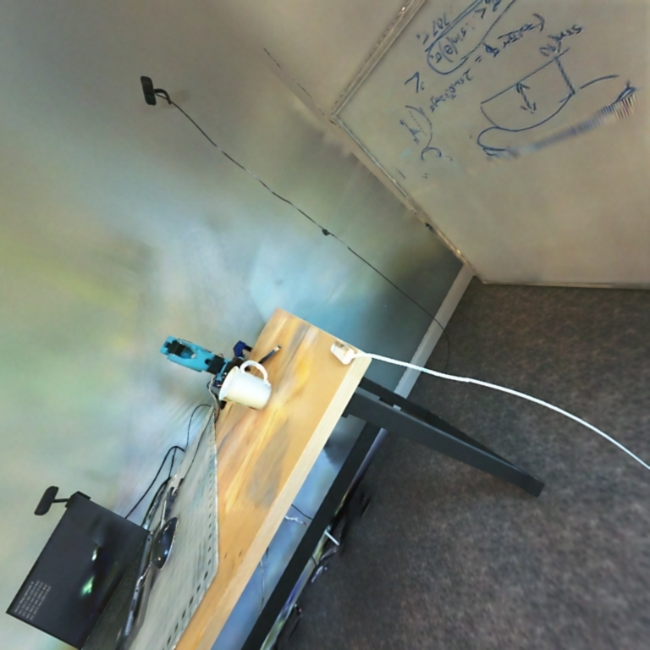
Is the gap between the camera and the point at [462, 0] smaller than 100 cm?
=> yes
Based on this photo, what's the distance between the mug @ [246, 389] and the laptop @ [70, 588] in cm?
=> 93.7
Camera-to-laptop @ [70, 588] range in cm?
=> 81.3
